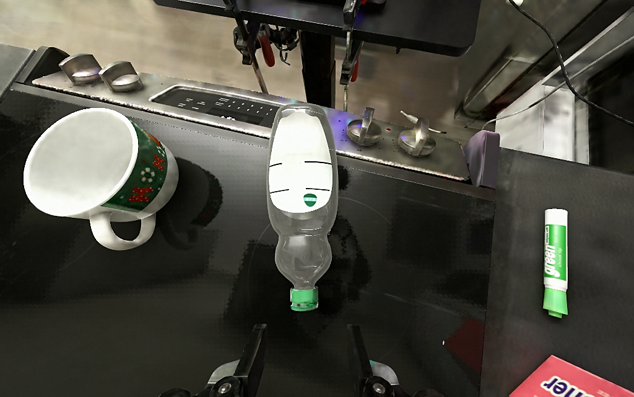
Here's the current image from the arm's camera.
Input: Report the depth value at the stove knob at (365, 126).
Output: About 0.285 meters.
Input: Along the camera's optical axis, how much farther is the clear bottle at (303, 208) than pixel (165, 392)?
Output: Something like 0.139 meters.
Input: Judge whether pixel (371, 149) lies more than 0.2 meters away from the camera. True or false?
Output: True.
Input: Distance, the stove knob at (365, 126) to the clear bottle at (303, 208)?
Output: Straight line: 0.146 meters.
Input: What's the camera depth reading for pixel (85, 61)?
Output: The camera is 0.368 meters from pixel (85, 61).
